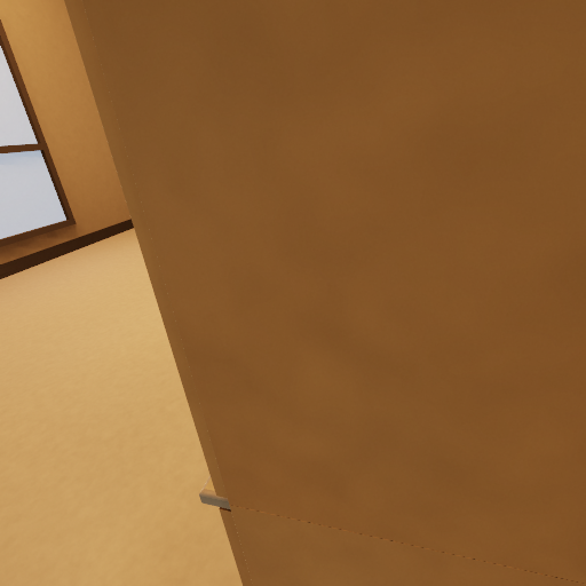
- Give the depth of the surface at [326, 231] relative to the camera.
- 10.9 centimeters
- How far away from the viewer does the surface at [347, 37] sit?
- 8.7 centimeters
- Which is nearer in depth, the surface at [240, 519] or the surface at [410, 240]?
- The surface at [410, 240]
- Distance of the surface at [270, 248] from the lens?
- 11.7 centimeters
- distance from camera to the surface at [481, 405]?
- 11.7 centimeters
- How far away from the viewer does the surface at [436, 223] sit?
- 9.8 centimeters
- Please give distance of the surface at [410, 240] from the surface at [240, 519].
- 16.6 centimeters
